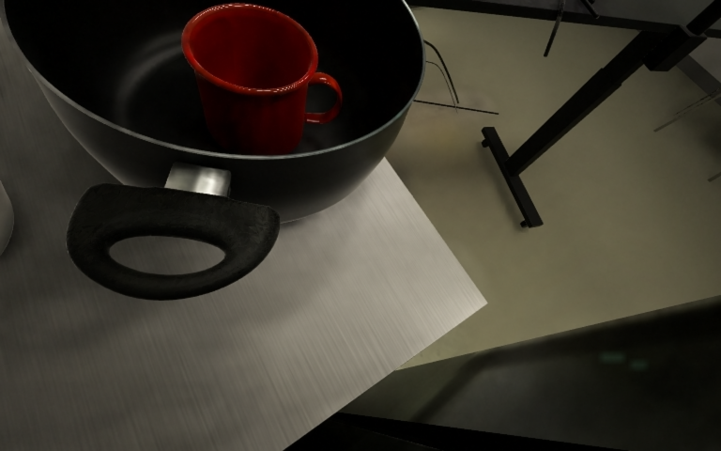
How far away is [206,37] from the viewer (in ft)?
0.824

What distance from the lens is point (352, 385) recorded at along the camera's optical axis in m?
0.233

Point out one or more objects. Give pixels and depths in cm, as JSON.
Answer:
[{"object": "red mug", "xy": [249, 114], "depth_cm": 24.2}]

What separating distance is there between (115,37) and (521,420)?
377mm

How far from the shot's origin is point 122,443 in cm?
18.9

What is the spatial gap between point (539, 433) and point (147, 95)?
0.346 m

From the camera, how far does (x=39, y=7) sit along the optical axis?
0.210 metres

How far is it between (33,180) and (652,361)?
1.167ft

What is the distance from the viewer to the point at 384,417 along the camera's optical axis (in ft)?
0.931

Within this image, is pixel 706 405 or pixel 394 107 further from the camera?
pixel 394 107

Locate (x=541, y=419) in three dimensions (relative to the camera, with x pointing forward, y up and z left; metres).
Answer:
(0.135, -0.075, -0.070)

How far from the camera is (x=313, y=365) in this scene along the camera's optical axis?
23.2cm

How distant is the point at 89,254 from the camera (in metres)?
0.128

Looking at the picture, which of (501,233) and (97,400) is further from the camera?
(501,233)

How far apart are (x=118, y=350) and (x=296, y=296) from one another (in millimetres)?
110

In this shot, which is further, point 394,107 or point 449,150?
point 449,150

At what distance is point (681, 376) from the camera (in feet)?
0.348

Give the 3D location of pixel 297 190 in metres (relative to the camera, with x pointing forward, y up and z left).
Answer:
(0.205, 0.021, 0.037)
